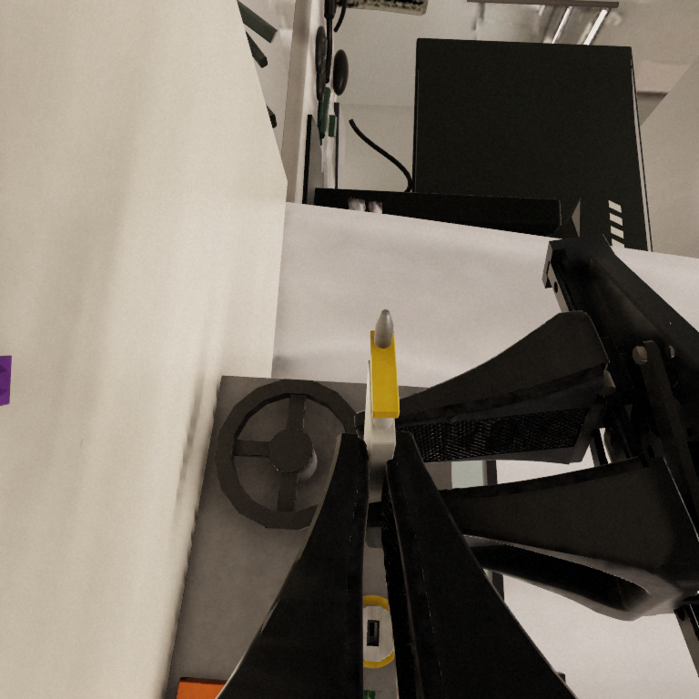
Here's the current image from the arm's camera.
The range from the camera to the flat rectangular block at x=385, y=381 is 0.093 m.
Relative to the camera, the surface at x=170, y=354 sits at a depth of 0.232 m.
Measured from the camera, the farther of the surface at x=467, y=682 and the surface at x=35, y=523 is the surface at x=35, y=523.
